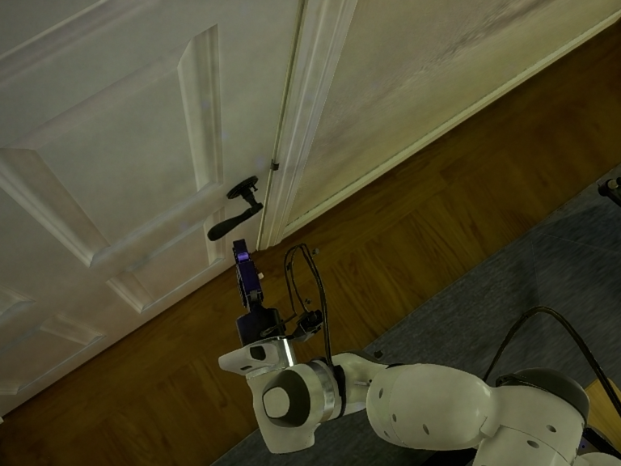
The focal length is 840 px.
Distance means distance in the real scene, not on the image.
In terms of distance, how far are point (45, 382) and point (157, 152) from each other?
1.331 meters

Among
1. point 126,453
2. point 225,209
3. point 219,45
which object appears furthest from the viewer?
point 126,453

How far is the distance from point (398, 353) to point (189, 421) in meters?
0.609

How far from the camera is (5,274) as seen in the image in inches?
44.09

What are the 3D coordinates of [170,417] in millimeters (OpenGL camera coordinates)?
(-381, -503, -2312)

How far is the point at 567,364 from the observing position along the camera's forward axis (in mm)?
2431

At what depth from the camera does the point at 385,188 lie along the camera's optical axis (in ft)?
8.168

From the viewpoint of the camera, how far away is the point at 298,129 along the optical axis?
1.362m

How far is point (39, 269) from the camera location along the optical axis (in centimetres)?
119.4

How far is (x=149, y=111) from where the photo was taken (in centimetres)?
91.0

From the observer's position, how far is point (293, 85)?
1134 mm

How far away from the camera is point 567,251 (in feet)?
8.193

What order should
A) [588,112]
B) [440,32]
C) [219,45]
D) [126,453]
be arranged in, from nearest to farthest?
1. [219,45]
2. [440,32]
3. [126,453]
4. [588,112]

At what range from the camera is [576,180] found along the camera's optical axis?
2.549m

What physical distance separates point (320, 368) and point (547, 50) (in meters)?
1.479

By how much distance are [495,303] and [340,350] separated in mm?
476

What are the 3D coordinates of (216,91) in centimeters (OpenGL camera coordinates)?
(-10.9, 16.5, -98.6)

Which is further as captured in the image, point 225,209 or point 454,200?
point 454,200

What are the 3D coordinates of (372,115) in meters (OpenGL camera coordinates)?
(0.123, 0.234, -1.670)

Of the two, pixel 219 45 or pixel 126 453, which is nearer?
pixel 219 45

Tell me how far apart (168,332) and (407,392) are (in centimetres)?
139.9

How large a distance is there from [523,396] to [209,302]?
1458 mm

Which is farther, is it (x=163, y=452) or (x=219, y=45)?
(x=163, y=452)
